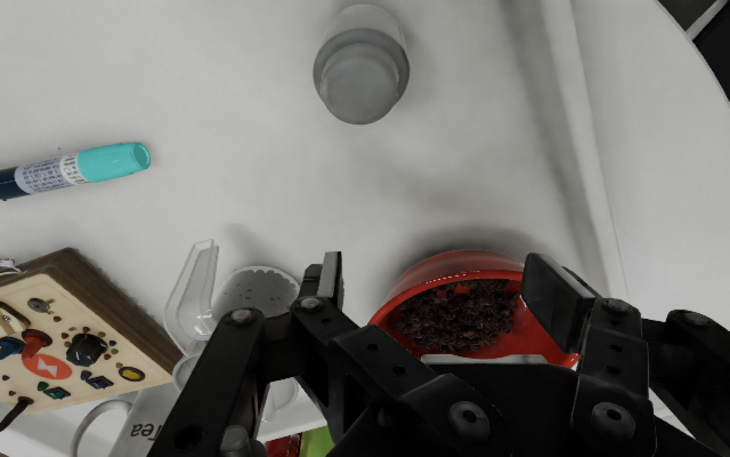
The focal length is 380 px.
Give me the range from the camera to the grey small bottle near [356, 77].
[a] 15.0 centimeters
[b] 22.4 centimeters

a

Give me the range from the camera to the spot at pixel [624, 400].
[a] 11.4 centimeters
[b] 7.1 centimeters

b

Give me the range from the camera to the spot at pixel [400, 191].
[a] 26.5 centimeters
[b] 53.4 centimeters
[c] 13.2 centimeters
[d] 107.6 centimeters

a

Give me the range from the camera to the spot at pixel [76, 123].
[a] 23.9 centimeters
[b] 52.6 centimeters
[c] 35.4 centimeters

a

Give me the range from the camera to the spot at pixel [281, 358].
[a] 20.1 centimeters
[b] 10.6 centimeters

b

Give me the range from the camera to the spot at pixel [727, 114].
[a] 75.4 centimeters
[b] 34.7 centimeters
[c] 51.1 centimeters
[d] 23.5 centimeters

d

